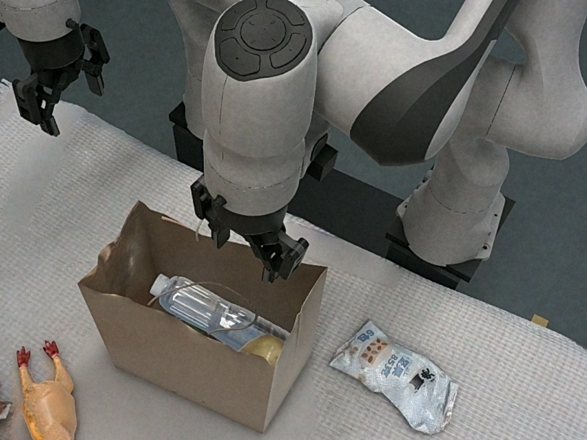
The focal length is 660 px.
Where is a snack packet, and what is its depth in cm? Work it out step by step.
Location: (406, 387)
Edges: (350, 340), (451, 415)
Apparent size = sqrt((451 - 350)^2 + (415 - 340)^2) = 126 px
Real size: about 19.7 cm
Depth = focal length * real size / apparent size = 660 * 19.7 / 126 = 103.2 cm
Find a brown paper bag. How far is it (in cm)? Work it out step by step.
Location: (137, 253)
Edges: (97, 260), (309, 357)
Apparent size = sqrt((309 - 97)^2 + (357 - 260)^2) = 233 px
Real size: about 34.1 cm
Depth = focal length * real size / apparent size = 660 * 34.1 / 233 = 96.6 cm
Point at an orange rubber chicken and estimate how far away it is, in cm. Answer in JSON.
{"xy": [46, 399], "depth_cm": 95.9}
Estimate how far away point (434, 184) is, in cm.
106.0
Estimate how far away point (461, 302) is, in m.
1.15
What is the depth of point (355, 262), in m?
1.18
